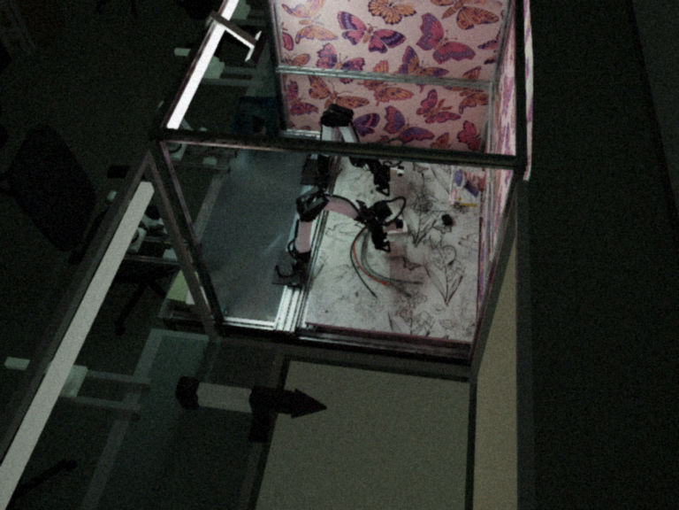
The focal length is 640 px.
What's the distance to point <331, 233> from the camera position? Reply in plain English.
Approximately 2.96 metres.
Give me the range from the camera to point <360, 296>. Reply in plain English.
Point <360, 296> sits about 2.73 metres away.
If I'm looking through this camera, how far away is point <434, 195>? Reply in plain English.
Roughly 3.08 metres.
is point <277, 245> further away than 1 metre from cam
Yes
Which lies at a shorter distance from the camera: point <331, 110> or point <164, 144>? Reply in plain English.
Point <164, 144> is closer to the camera.
